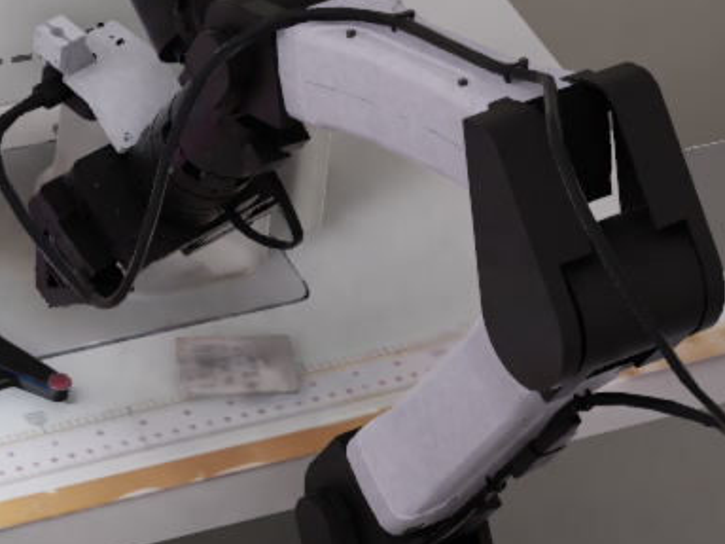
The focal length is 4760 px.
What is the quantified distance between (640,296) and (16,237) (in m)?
0.655

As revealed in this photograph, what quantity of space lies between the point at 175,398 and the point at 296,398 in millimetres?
66

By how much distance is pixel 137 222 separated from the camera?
240.9 centimetres

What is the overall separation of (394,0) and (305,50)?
0.051 metres

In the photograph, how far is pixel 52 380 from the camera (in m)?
2.567

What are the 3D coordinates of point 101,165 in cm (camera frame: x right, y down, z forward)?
(-13.3, -5.4, 241.5)

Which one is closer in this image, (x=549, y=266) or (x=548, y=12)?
(x=549, y=266)

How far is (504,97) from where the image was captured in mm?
2127

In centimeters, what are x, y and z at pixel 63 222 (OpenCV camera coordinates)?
(-15.2, -2.5, 241.4)

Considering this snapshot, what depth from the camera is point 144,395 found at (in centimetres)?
258.5

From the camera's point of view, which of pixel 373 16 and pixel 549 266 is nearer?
pixel 549 266

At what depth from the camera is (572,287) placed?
2095mm

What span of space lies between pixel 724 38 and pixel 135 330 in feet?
4.749

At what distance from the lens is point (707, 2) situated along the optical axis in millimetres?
3956

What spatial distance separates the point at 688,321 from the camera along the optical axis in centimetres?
213.2

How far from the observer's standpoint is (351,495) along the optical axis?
2.328 metres

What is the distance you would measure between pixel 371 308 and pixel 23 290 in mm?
195

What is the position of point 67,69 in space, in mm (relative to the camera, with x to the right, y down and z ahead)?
(-151, -103, 2428)

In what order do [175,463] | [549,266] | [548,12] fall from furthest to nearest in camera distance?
[548,12]
[175,463]
[549,266]

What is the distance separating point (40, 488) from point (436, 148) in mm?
434

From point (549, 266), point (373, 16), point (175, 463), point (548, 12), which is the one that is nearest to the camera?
point (549, 266)

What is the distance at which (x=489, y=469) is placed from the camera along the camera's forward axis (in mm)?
2255
